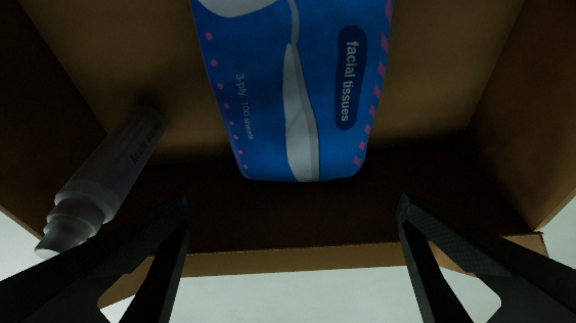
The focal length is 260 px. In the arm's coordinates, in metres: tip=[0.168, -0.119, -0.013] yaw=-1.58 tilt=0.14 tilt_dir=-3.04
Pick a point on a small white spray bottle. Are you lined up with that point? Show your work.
Small white spray bottle: pixel (98, 188)
Where the gripper would land: (292, 130)
Error right in the image ≈ -0.101 m
Error up in the image ≈ -0.004 m
Image right, in the arm's axes = (cos(yaw), sin(yaw)) = (cos(-1.58), sin(-1.58)) = (-0.009, -1.000)
Image up, in the arm's axes = (-sin(yaw), cos(yaw)) = (1.000, -0.009)
Move = error right · image right + error up · image up = -0.101 · (-0.009, -1.000) + (-0.004) · (1.000, -0.009) = (-0.003, 0.101) m
Goal = tip + move = (0.168, -0.119) + (-0.003, 0.101) = (0.165, -0.018) m
Distance to move = √((-0.003)² + 0.101²) = 0.101 m
Lined up (within 0.02 m)? 0.101 ≥ 0.02, so no
